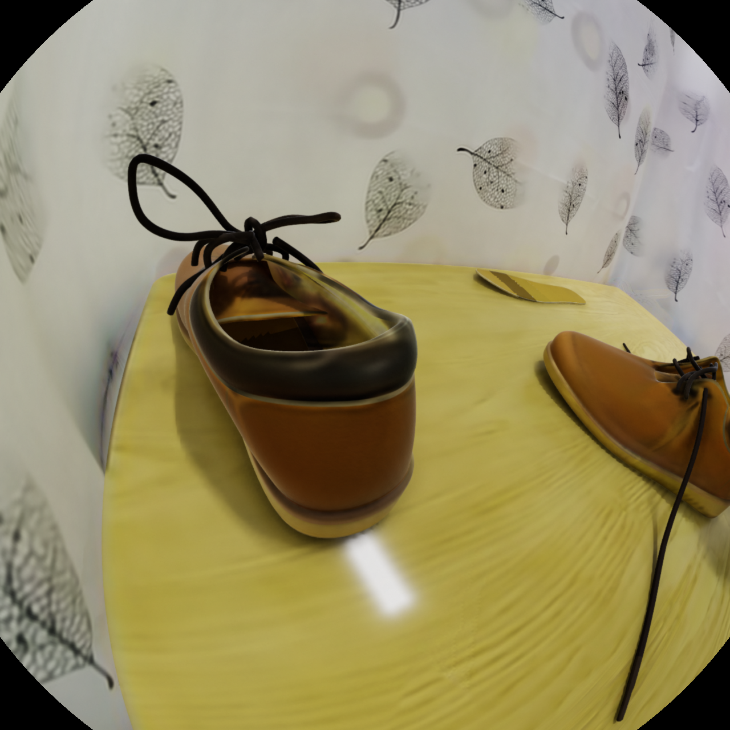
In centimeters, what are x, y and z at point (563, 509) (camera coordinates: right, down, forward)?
(11.9, 8.7, 14.9)

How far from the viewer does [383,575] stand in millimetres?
115

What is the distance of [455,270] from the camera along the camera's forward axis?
39.5 centimetres

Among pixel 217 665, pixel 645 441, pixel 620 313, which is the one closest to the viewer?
pixel 217 665

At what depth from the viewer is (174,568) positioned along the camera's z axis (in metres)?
0.096

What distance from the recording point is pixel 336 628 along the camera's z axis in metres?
0.093

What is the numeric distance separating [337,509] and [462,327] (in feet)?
0.733

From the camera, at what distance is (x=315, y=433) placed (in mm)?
86

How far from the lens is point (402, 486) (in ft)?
0.382

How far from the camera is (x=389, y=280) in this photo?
0.330 m

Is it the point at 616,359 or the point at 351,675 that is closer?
the point at 351,675

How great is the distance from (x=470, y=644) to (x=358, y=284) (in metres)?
0.301

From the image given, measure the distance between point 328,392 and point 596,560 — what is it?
0.183 meters

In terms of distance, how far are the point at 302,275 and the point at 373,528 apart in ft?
0.432

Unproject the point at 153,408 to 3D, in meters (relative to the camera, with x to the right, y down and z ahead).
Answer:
(-0.125, 0.025, 0.155)

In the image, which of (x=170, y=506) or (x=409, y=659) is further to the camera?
(x=170, y=506)

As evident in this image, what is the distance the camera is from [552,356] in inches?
9.13
